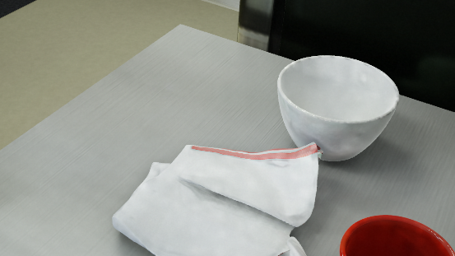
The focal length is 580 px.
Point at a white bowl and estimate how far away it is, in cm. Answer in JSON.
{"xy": [320, 93], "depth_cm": 68.8}
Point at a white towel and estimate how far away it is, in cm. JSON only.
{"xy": [184, 208], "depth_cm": 54.1}
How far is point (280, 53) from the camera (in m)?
0.903
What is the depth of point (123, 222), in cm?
51.9
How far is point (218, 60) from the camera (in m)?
0.800
